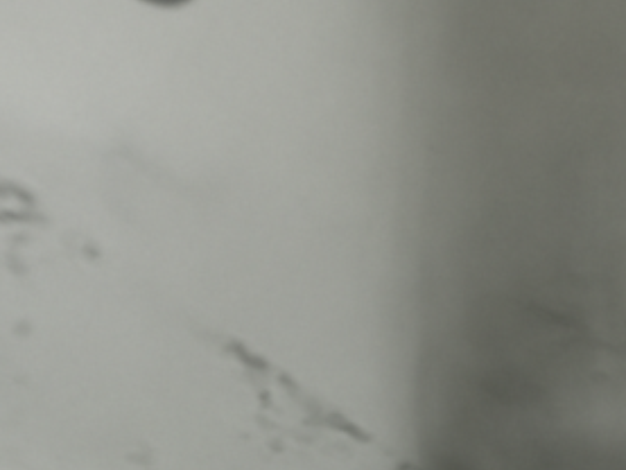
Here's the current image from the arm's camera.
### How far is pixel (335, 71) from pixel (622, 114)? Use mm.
37 millimeters.

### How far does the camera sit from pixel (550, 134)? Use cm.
12.6 centimeters.

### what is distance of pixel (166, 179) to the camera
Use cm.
13.7 centimeters.

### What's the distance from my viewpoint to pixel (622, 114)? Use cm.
12.4 centimeters.

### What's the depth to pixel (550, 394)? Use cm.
14.6 centimeters.

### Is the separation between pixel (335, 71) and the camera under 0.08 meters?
No.

